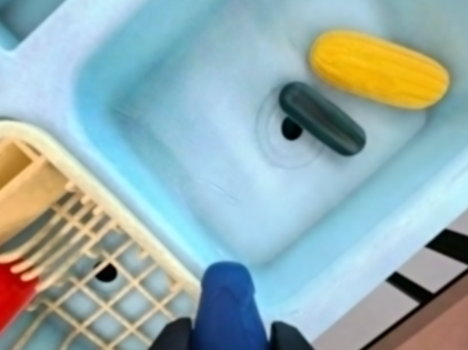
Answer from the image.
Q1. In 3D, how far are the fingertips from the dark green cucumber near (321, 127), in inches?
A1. About 5.5 in from the dark green cucumber near (321, 127).

